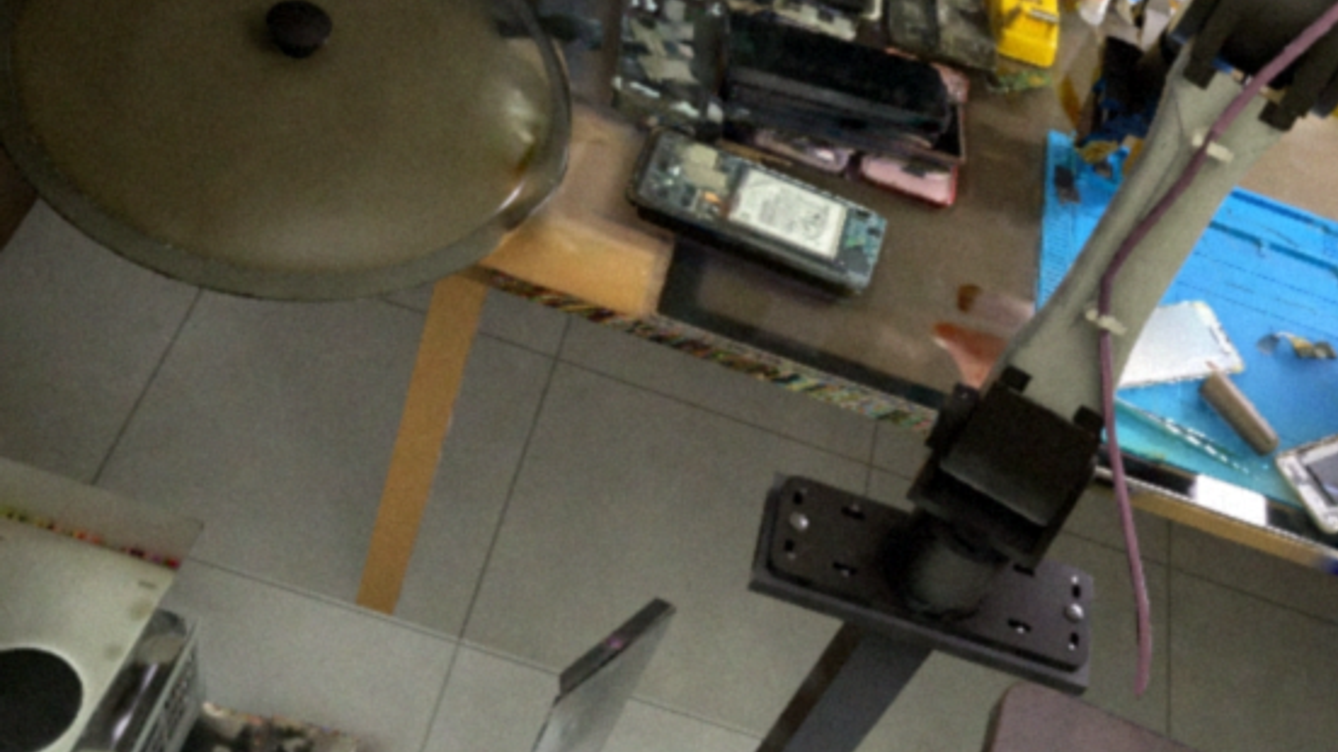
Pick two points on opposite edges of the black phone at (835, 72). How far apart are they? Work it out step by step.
Real size: about 17.4 cm
Edges: (720, 40), (950, 104)
Size in pixels = sqrt((950 - 720)^2 + (104 - 40)^2) = 239 px
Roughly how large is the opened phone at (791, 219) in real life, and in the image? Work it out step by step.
Real size: about 17.2 cm
Edges: (637, 162), (877, 252)
Size in pixels = sqrt((877 - 637)^2 + (252 - 162)^2) = 256 px
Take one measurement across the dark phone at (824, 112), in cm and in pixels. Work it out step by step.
Real size: about 15.7 cm
Edges: (727, 85), (935, 144)
Size in pixels = sqrt((935 - 727)^2 + (144 - 85)^2) = 216 px
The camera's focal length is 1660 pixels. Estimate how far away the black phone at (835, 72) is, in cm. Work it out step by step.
Depth = focal length * real size / size in pixels = 1660 * 17.4 / 239 = 120.9 cm
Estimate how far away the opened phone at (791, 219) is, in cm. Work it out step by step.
Depth = focal length * real size / size in pixels = 1660 * 17.2 / 256 = 111.5 cm
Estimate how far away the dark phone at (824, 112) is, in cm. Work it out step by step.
Depth = focal length * real size / size in pixels = 1660 * 15.7 / 216 = 120.7 cm
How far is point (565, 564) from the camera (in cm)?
179.5
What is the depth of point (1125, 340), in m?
0.871
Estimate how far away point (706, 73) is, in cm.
118.9
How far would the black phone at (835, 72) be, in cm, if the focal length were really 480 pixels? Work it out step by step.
Depth = focal length * real size / size in pixels = 480 * 17.4 / 239 = 34.9 cm
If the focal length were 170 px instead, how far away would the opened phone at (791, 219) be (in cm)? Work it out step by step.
Depth = focal length * real size / size in pixels = 170 * 17.2 / 256 = 11.4 cm
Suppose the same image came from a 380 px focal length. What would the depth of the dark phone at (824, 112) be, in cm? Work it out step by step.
Depth = focal length * real size / size in pixels = 380 * 15.7 / 216 = 27.6 cm
